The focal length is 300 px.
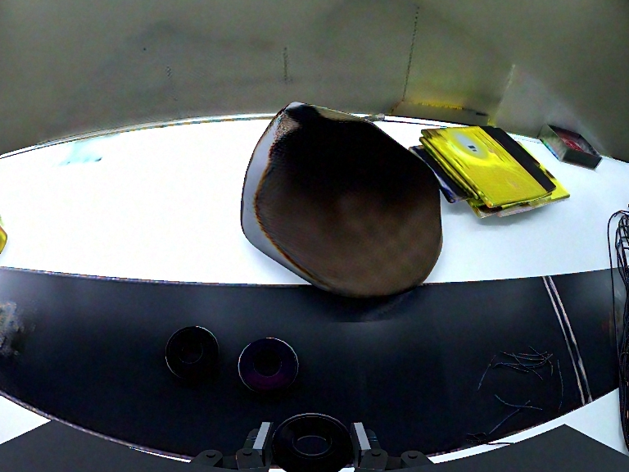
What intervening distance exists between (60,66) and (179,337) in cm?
62.8

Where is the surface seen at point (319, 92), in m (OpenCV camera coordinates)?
(0.008, -0.266, 0.519)

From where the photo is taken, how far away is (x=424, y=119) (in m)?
0.551

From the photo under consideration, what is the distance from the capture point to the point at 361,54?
0.460m

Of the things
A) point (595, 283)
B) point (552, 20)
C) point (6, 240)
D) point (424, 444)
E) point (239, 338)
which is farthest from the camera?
point (552, 20)

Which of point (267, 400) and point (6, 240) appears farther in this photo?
point (6, 240)

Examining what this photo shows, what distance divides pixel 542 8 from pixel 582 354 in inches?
22.98

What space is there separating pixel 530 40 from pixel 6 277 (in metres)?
0.990

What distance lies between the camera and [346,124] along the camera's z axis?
30.9 centimetres

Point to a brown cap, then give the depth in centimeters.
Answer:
(352, 242), 28.6 centimeters

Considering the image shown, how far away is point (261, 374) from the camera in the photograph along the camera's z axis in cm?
24.4

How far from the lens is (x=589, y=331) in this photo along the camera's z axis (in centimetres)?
25.5

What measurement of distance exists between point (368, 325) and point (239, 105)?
1.530 ft

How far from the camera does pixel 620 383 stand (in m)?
0.196

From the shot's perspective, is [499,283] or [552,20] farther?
[552,20]

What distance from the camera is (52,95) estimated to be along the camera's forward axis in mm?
450

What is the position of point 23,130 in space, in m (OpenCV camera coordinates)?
(-0.761, -0.275, 0.497)

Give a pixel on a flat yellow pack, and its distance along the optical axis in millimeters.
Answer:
[464, 147], 415 millimeters

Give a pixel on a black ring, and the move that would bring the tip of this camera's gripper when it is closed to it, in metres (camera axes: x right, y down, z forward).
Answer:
(290, 429), offset (-0.014, -0.008, -0.001)

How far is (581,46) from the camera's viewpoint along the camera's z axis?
36.9cm
